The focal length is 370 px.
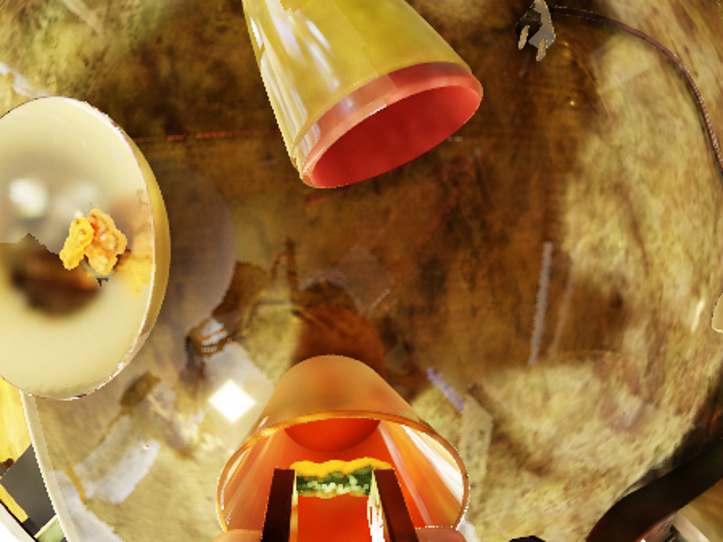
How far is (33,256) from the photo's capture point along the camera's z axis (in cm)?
13.9

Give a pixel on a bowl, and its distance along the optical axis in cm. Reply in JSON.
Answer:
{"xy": [4, 245], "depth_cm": 12.5}

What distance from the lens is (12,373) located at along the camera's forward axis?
0.105m

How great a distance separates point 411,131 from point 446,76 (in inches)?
2.54

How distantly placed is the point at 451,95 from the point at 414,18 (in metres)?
0.042

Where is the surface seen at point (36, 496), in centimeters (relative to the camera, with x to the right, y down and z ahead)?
(-115.7, 90.2, 82.8)

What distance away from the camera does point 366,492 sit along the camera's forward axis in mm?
106

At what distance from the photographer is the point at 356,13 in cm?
9.6

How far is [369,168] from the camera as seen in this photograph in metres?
0.163

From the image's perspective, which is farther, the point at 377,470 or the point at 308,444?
the point at 308,444

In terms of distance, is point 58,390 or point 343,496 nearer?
point 58,390

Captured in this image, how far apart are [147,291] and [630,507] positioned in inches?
13.89

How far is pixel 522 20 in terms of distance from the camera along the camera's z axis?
0.528 ft

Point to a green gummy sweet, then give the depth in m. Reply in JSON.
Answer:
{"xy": [340, 481], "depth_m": 0.103}

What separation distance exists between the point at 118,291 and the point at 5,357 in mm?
68

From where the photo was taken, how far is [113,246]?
0.147 metres

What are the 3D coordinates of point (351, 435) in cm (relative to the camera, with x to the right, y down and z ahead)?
(-0.3, 8.3, 17.6)

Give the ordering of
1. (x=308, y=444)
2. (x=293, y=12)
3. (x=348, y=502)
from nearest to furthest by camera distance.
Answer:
1. (x=293, y=12)
2. (x=348, y=502)
3. (x=308, y=444)

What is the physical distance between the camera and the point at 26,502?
82.2 cm

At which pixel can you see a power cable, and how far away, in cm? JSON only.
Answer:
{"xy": [535, 31], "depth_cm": 16.4}
